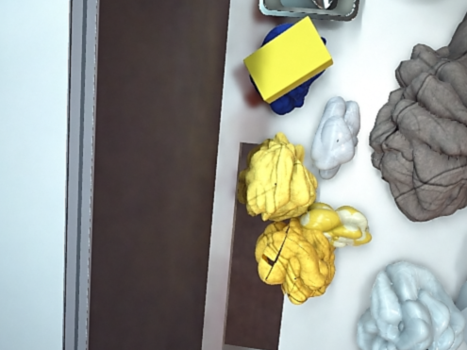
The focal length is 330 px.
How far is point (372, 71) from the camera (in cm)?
49.8
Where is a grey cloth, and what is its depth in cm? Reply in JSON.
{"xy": [444, 172], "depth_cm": 44.1}
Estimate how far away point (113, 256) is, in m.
0.23
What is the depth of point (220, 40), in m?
0.46
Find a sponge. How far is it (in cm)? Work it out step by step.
Position in the image: (280, 70)
Edge pixels: (253, 81), (321, 39)
Apparent size = sqrt((321 - 253)^2 + (81 - 39)^2) = 80 px
Physical size ≈ 10.0 cm
Depth = focal length * physical size / apparent size = 330 * 10.0 / 80 = 41.2 cm
